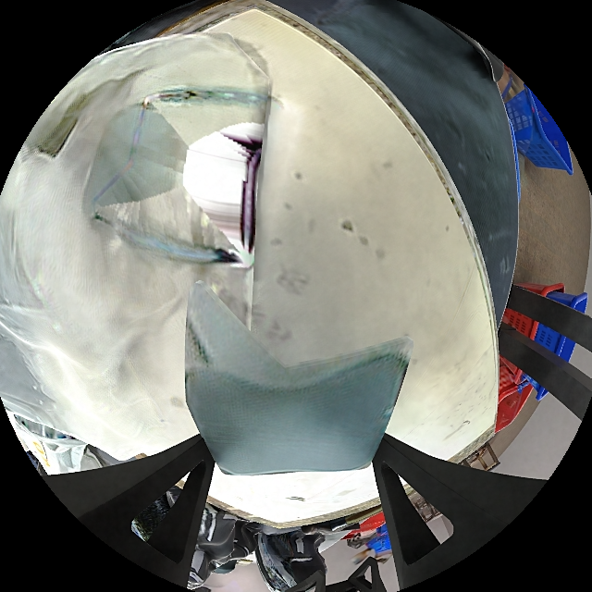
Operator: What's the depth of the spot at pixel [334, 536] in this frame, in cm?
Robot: The camera is 29.3 cm from the spot at pixel [334, 536].
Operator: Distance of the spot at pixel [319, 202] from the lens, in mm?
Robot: Depth: 77 mm.
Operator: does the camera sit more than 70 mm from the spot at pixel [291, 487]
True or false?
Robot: True.
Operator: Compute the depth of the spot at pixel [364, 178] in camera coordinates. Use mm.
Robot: The camera is 74 mm from the spot at pixel [364, 178].
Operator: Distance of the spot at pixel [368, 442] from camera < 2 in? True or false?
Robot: False.
